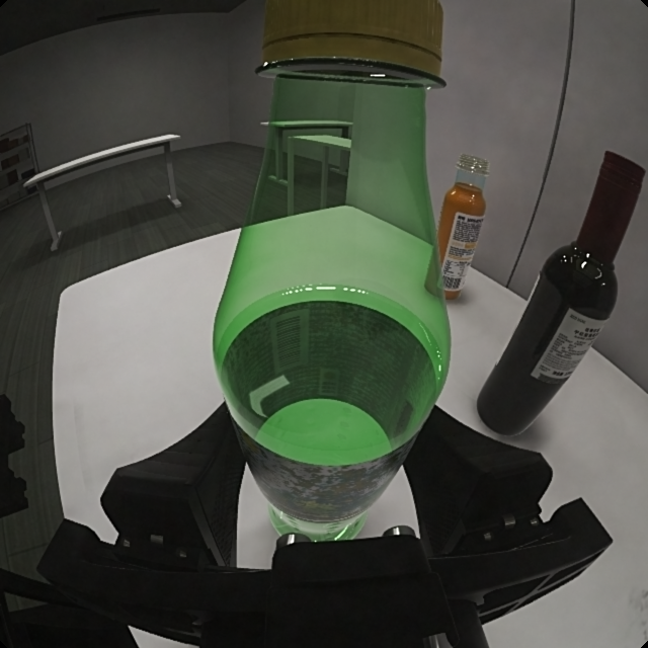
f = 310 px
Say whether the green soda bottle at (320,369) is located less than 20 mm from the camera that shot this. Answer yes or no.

no

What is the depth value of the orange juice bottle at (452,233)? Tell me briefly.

334 mm, roughly.

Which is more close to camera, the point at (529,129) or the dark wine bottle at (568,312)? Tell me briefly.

The dark wine bottle at (568,312).

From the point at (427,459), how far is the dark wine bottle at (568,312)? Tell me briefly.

Best guess: 144 mm.

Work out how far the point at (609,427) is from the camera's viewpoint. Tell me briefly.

228 mm from the camera.

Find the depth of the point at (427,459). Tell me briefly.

Estimated at 89 mm.

